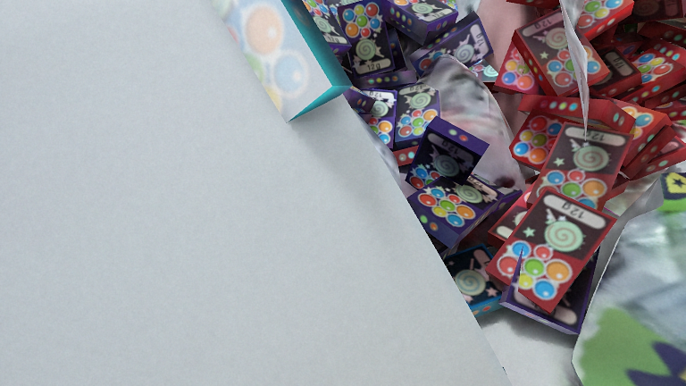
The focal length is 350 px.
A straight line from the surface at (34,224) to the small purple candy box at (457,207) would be 24.1 cm long.
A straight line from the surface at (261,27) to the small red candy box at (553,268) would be 22.9 cm long.
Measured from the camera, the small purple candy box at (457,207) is 26.3 cm away.
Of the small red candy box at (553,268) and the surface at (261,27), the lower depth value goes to the surface at (261,27).
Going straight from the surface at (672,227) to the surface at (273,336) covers 28.2 cm.
